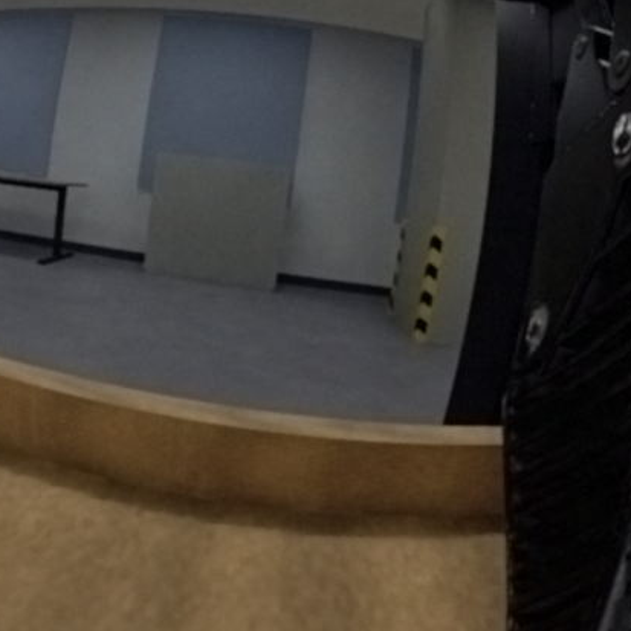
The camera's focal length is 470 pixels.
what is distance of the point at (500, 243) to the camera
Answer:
66.0 cm
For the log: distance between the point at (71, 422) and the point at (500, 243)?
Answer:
67.6 cm
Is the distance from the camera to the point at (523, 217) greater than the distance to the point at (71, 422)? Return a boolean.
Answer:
true
